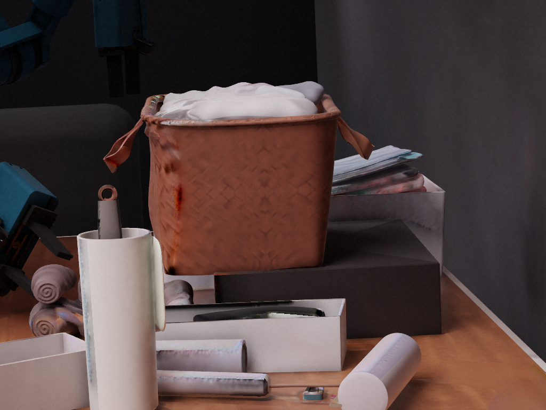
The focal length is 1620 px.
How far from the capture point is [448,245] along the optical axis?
279.0 centimetres

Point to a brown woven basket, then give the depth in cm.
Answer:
[202, 225], 179.2 cm

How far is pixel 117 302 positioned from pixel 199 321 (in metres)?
0.252

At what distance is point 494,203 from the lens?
238.6 cm

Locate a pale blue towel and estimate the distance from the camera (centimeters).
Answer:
(356, 167), 216.5 centimeters

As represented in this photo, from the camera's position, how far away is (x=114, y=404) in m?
1.523

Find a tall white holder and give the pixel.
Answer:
(122,365)

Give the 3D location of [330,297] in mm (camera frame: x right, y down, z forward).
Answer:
(64, 103, 1806)

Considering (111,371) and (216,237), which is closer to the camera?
(111,371)

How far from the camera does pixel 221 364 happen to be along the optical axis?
5.351ft

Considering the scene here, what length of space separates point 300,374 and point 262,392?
0.110m

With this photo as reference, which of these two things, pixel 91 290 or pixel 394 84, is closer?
pixel 91 290

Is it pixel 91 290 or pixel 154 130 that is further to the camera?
pixel 154 130

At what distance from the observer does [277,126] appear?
1.761 m

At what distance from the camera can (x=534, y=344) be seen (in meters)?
2.172

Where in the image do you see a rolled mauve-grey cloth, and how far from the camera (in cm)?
[44, 281], 184.8 cm

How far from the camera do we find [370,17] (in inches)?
142.18

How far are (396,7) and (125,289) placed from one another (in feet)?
5.961

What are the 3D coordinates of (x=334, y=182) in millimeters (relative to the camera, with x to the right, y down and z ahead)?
(82, -29, 2148)

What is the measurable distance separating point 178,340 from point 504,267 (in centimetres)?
80.3

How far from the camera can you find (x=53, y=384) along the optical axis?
5.087ft
